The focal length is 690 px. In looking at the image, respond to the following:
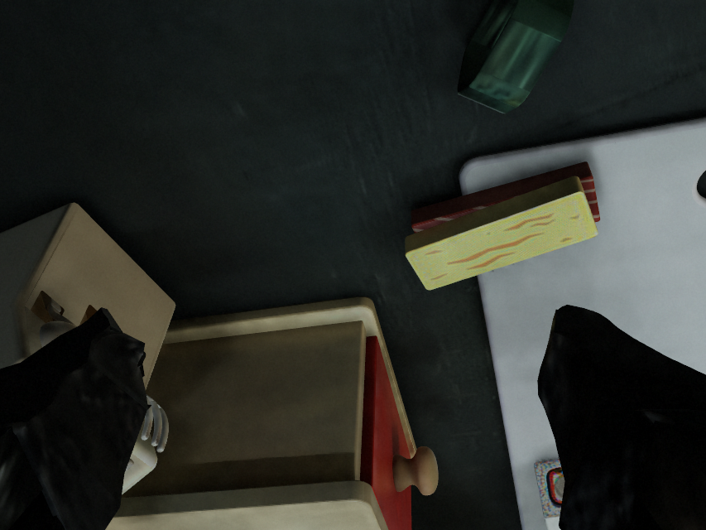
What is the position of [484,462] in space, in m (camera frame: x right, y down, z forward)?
(0.086, 0.128, 0.445)

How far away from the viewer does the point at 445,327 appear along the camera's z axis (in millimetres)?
358

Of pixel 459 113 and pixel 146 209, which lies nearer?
pixel 459 113

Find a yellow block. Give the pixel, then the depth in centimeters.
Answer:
(484, 247), 28.1 centimeters

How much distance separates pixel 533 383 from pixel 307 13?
23.3cm

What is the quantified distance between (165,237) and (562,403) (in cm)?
26.6

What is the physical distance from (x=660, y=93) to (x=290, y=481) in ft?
0.701

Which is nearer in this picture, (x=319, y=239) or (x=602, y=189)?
(x=602, y=189)

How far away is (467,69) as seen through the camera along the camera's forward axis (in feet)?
0.806

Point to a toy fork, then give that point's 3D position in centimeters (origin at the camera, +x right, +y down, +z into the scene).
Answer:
(155, 410), at (-7.9, 5.8, 27.7)

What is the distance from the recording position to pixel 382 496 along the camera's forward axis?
1.013ft

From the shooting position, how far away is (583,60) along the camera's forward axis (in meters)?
0.254

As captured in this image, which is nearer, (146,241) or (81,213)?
(81,213)

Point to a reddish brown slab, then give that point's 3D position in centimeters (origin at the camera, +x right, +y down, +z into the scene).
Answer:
(464, 208), at (4.6, -2.3, 28.4)

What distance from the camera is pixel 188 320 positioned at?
358mm

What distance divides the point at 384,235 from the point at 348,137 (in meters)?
0.055

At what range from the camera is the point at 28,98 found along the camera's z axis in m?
0.277

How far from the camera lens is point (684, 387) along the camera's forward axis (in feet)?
0.229

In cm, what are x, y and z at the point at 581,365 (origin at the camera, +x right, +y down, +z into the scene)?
(2.6, 1.2, 7.8)

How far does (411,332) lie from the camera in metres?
0.362
